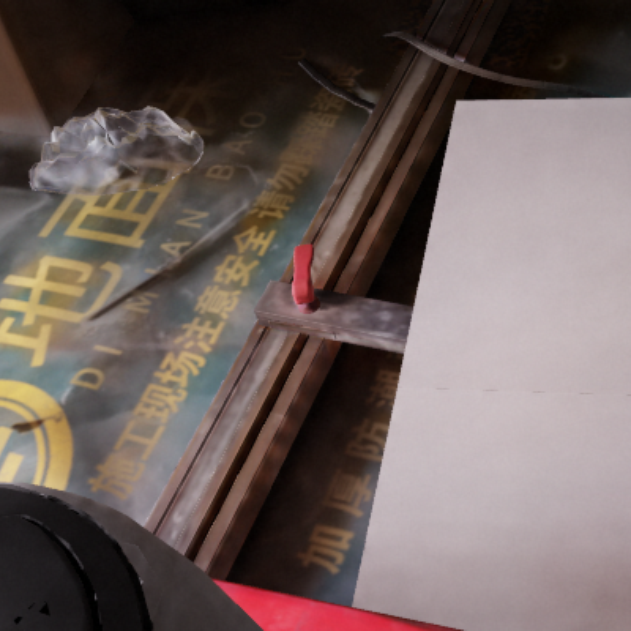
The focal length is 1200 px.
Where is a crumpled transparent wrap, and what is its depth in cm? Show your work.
Location: (92, 141)
Edge pixels: (41, 153), (203, 148)
Span in pixels = √((203 - 41)² + (153 - 148)²) = 162 px
Physical span ≈ 14.5 cm
Distance = focal length × physical span / span in pixels = 1200 × 14.5 / 162 = 107.4 cm
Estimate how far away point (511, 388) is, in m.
0.784
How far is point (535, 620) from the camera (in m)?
0.681
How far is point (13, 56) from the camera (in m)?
1.056
